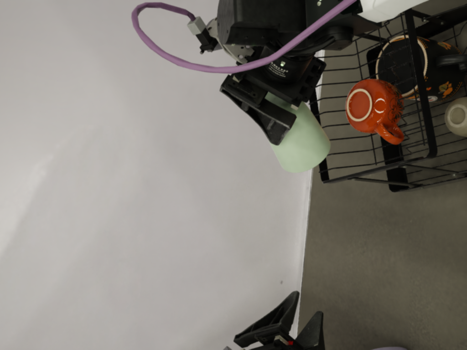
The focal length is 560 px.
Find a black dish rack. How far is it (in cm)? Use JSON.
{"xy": [396, 159], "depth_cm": 104.1}
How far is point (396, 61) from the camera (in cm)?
92.5
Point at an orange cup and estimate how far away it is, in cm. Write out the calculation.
Position in the image: (362, 105)
Edges: (369, 133), (389, 83)
Apparent size = √((389 − 369)² + (133 − 83)²) = 54 px
Actual size ≈ 8.0 cm
Distance from the camera = focal length × actual size ÷ apparent size = 560 × 8.0 ÷ 54 = 83.0 cm
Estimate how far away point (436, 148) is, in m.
0.754
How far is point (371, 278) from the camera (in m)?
1.144
